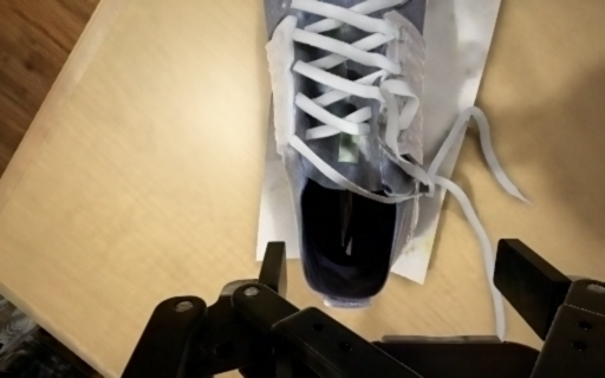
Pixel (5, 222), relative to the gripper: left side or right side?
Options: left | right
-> left
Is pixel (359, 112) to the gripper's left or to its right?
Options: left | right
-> left
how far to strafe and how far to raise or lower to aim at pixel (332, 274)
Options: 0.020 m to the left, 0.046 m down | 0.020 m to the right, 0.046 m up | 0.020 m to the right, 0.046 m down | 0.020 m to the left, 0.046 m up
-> 0.020 m to the left, 0.046 m down
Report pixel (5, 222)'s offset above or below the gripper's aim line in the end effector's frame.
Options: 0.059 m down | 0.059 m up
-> 0.059 m down
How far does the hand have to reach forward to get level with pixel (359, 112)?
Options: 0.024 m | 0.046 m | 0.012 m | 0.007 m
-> 0.024 m
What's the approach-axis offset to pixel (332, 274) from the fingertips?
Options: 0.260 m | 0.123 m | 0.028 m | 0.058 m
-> 0.058 m
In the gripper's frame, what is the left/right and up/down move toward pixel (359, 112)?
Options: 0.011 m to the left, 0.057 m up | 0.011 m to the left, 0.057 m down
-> 0.011 m to the left, 0.057 m up
